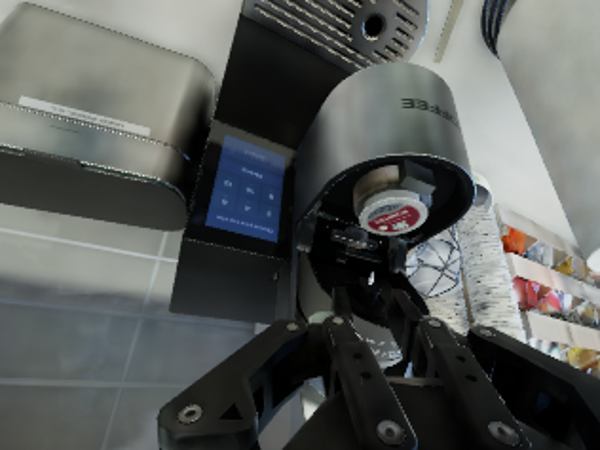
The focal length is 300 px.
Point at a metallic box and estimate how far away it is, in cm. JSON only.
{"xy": [57, 103], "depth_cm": 32.2}
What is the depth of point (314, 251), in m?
0.262
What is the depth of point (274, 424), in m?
0.518
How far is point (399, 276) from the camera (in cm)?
28.6
